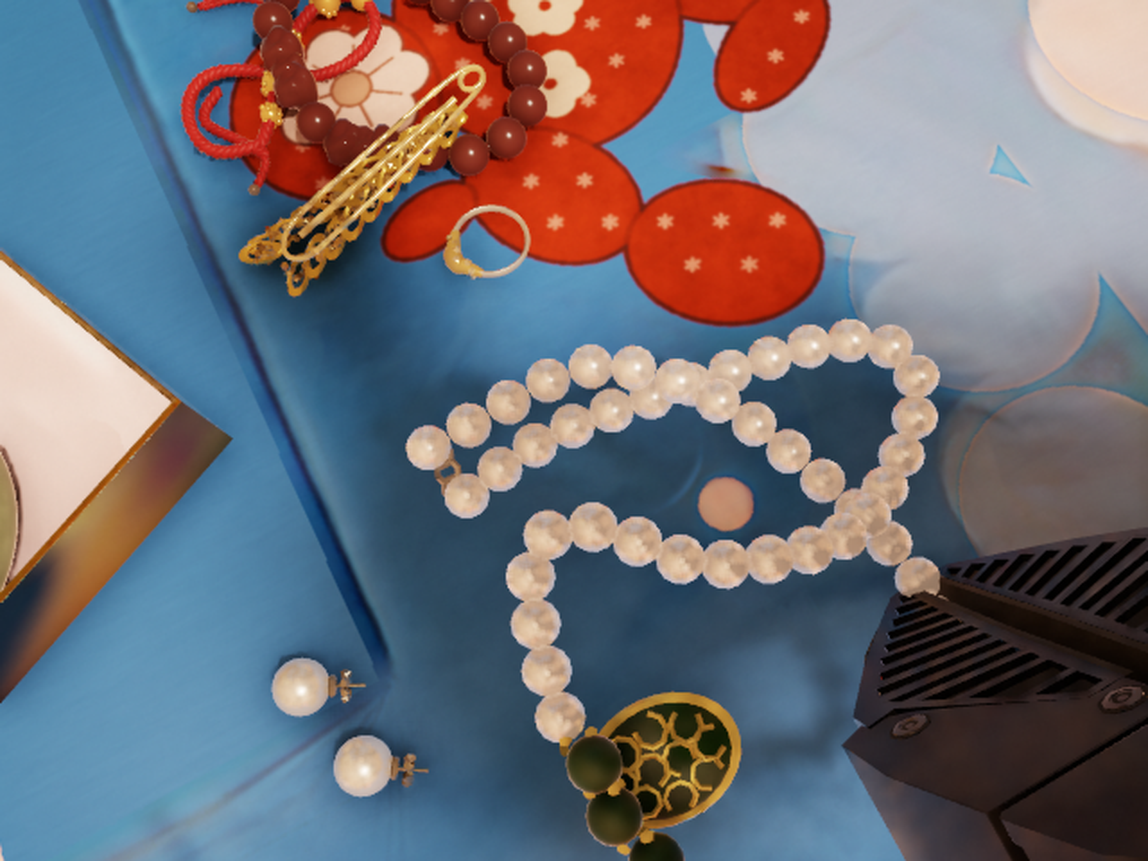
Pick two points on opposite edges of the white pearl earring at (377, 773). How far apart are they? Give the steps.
Physical size: about 1.1 cm
Edges: (367, 796), (388, 748)
Size in the image = sqrt((388 - 367)^2 + (796 - 748)^2) = 52 px
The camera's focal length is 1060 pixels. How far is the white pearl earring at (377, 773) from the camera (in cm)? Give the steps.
Distance = focal length * physical size / size in the image = 1060 * 1.1 / 52 = 22.4 cm
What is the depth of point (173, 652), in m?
0.265
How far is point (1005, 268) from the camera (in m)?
0.273
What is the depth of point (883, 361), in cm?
18.2
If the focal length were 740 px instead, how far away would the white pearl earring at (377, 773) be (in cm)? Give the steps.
Distance = focal length * physical size / size in the image = 740 * 1.1 / 52 = 15.7 cm
